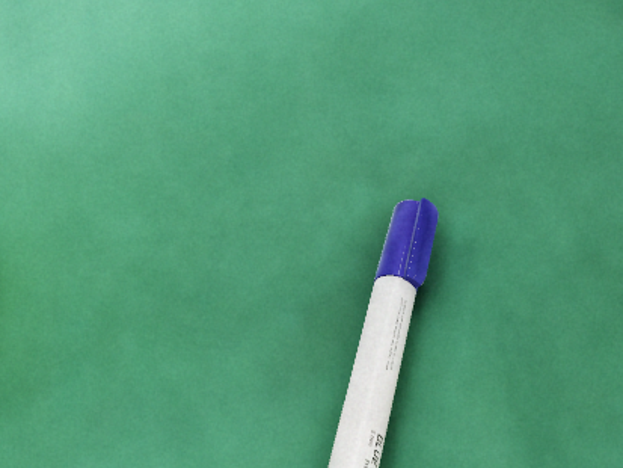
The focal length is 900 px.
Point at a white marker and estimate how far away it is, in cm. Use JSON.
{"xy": [362, 418], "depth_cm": 28.0}
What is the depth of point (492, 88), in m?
0.386
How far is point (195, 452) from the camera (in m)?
0.297
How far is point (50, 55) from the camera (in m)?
0.452
